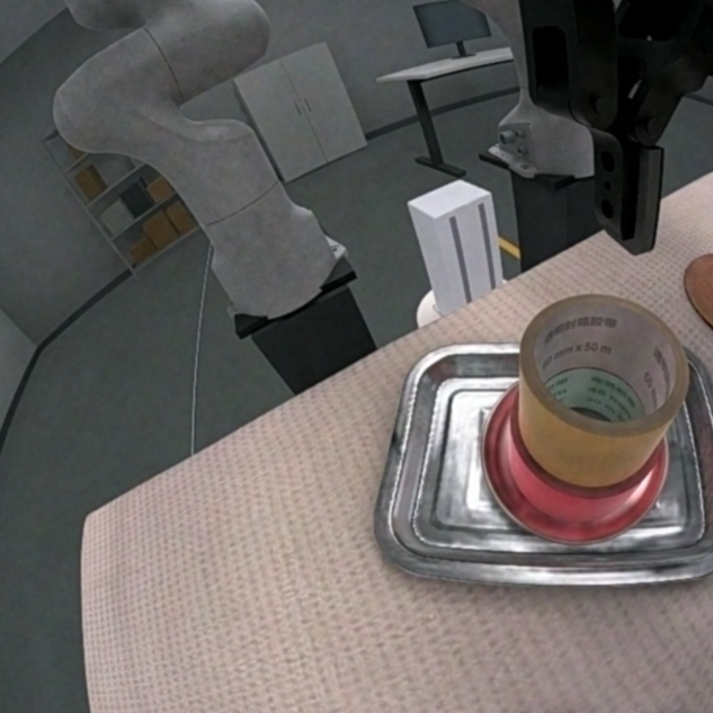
Query: In terms of depth, which comes first from the camera: the yellow tape at pixel (612, 327) or the spot at (403, 496)?
Result: The yellow tape at pixel (612, 327) is closest.
Query: the depth at the red tape at pixel (581, 506)?
Result: Looks like 6.6 in.
Query: Measure how far the yellow tape at pixel (612, 327) and the red tape at pixel (581, 506) are from each other.
Result: I'd say 4.1 in.
Query: Say the depth of the spot at (623, 516).
Result: I'd estimate 6.9 in.
